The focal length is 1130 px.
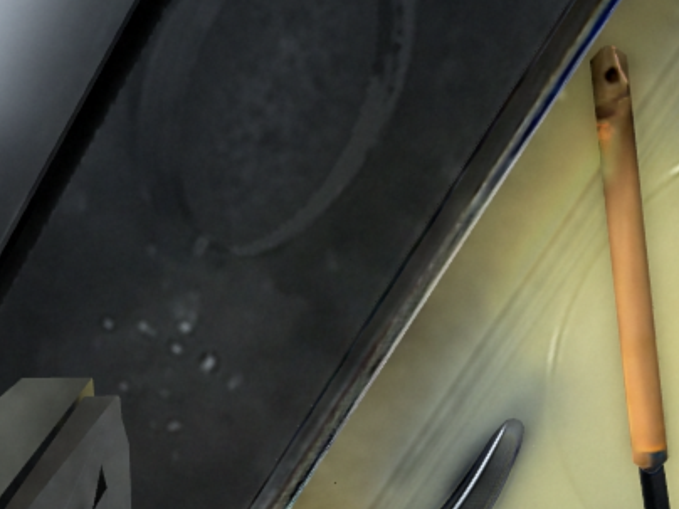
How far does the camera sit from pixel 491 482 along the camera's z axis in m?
0.481

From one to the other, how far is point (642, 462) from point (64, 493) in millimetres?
445

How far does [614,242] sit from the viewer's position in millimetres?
454

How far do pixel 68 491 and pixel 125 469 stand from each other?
0.035 feet

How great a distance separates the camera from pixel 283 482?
343 millimetres

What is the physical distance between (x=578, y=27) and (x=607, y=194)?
15.4cm

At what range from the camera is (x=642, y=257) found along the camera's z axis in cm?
45.4

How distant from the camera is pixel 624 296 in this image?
45.8 cm

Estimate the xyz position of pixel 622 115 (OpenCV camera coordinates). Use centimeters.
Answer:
(11.2, -5.5, 44.2)

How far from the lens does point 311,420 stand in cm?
33.8

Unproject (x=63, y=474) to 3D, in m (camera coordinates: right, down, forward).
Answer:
(-0.014, 0.011, 0.059)

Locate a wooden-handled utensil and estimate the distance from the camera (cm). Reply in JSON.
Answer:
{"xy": [634, 356], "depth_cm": 46.2}

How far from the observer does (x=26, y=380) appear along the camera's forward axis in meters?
0.071

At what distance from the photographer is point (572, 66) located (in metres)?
0.311

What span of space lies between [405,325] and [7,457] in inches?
10.77
